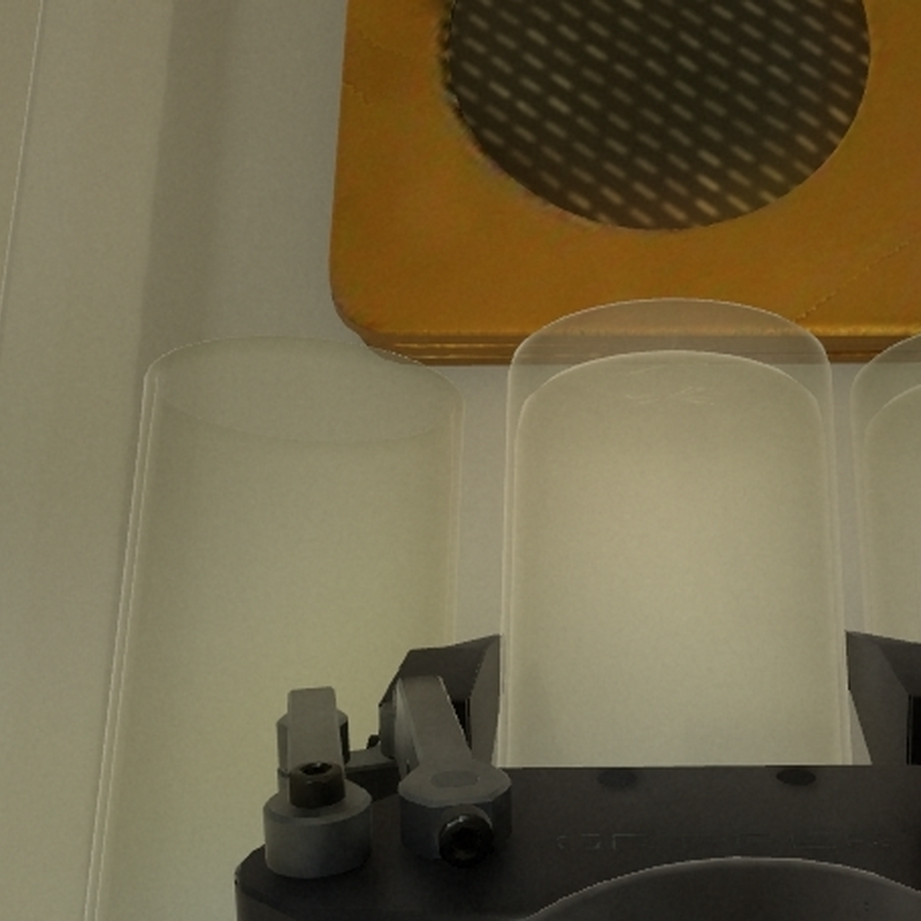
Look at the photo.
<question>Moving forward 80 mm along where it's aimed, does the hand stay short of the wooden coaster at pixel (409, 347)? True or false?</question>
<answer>False</answer>
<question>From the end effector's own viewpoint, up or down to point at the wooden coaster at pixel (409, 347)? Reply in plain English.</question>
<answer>As shown by the wrist cam, the gripper reaches the wooden coaster at pixel (409, 347) in aim by moving up.</answer>
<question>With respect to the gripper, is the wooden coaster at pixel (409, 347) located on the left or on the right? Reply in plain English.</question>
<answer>With the gripper as reference, the wooden coaster at pixel (409, 347) sits to the left.</answer>
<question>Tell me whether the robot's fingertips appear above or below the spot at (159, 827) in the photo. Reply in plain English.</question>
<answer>The robot's fingertips appear above the spot at (159, 827) in the photo.</answer>
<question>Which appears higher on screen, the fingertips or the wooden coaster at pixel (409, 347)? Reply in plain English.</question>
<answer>The wooden coaster at pixel (409, 347) is higher in the picture.</answer>
